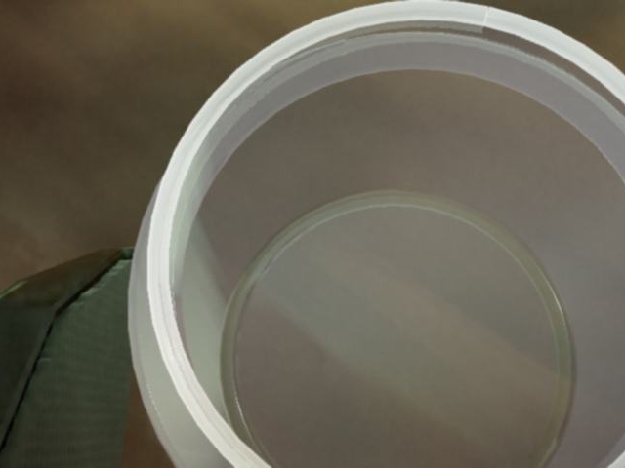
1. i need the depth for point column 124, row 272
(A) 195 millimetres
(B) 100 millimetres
(B)
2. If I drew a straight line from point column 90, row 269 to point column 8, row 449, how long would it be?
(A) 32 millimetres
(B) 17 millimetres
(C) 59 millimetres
(A)
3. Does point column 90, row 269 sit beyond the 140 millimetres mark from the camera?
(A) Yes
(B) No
(B)
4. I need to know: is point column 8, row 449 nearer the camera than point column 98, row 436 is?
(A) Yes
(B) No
(A)
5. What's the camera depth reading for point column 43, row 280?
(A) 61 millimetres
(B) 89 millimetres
(B)
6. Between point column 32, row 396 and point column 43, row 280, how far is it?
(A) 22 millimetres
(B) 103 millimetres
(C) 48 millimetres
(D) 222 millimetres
(A)
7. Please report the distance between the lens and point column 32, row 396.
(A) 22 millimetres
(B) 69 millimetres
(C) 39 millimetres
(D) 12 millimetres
(B)
